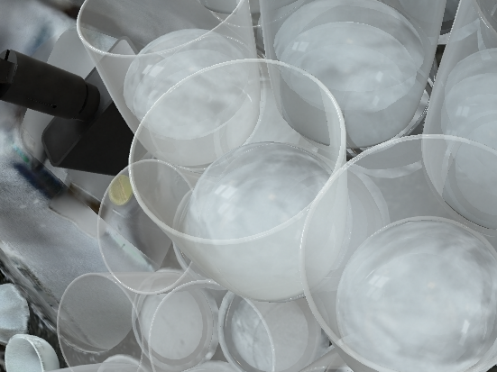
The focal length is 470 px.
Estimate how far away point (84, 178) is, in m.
0.680
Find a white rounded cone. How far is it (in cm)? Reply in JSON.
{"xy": [11, 317], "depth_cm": 41.3}
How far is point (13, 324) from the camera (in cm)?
41.4
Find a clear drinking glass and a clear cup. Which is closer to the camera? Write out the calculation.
Clear drinking glass: at (253, 208), depth ≈ 19.0 cm
Clear cup: at (393, 331), depth ≈ 14.9 cm
Depths: 14.9 < 19.0
Closer to the camera: clear cup
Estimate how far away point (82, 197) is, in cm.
67.4
